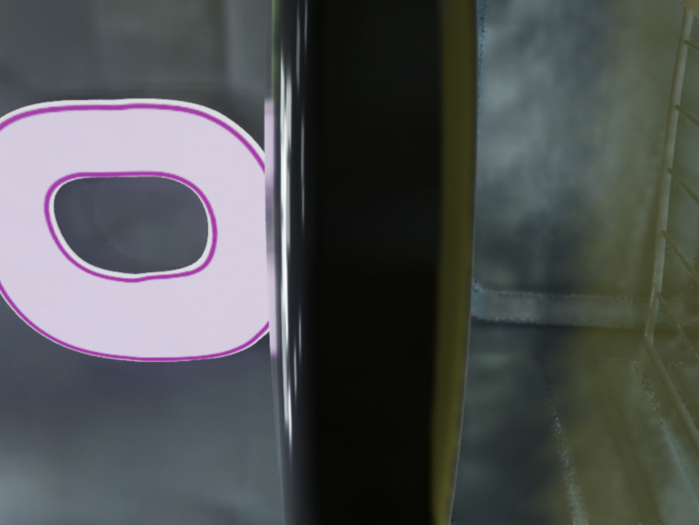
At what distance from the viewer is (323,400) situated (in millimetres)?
74

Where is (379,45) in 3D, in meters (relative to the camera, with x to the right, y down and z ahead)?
(0.002, -0.018, 0.065)

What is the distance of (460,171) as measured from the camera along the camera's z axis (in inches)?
2.73

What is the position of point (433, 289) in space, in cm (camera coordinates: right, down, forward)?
(0.7, 0.2, 7.2)

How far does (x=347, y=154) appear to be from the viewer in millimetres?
67

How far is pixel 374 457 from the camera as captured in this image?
78mm

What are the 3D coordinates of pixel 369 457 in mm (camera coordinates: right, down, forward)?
(2, 19, 78)

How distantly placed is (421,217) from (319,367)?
0.017m

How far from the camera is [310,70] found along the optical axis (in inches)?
2.57

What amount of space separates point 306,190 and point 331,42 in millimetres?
12

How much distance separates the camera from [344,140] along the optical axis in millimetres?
67

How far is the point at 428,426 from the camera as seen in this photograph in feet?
0.253

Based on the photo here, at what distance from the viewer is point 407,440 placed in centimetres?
7.8

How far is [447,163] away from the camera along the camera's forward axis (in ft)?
0.224

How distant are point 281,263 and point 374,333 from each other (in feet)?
0.035
